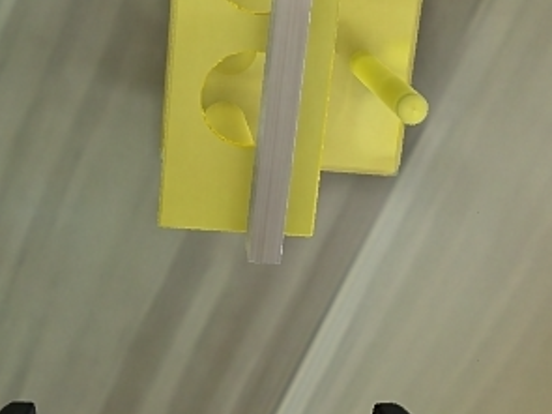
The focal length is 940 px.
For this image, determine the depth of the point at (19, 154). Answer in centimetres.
~30.8 cm
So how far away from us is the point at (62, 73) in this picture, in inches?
~11.9 in
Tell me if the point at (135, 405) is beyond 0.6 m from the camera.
no
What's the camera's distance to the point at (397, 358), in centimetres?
~34.6 cm
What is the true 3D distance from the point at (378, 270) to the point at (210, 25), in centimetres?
~14.4 cm
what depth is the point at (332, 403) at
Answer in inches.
~13.7 in
